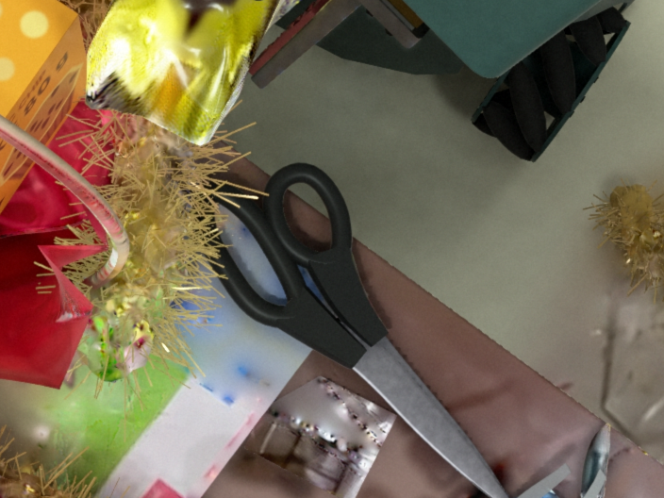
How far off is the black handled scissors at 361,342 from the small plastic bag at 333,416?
~3.3 cm
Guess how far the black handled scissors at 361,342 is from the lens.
~79.4 cm
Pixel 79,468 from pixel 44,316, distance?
~9.9 cm
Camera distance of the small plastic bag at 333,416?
~79.5 cm
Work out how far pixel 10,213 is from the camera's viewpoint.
~72.6 cm
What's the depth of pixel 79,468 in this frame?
~78.1 cm
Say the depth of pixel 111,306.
~72.0 cm
